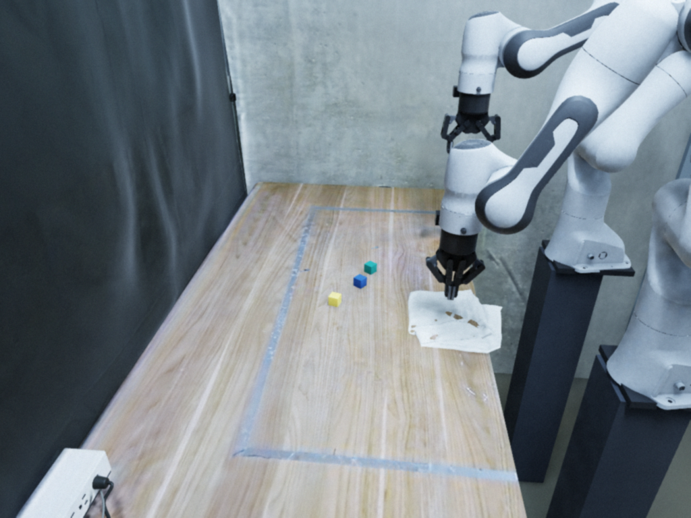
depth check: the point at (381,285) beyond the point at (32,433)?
yes

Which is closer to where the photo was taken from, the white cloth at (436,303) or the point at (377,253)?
the white cloth at (436,303)

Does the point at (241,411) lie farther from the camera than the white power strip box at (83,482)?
yes

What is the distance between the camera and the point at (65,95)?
~76.0 cm

